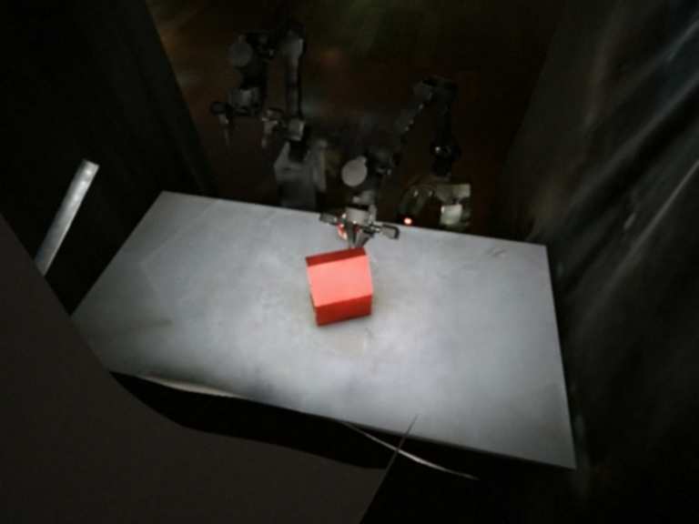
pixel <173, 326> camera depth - 39.4 inches
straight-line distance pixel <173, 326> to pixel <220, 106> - 21.7 inches
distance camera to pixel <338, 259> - 35.4 inches
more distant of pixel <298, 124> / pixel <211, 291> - pixel <298, 124>
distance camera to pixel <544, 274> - 43.1 inches
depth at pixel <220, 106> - 37.9 inches
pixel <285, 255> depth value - 44.9 inches
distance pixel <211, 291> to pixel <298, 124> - 23.4 inches
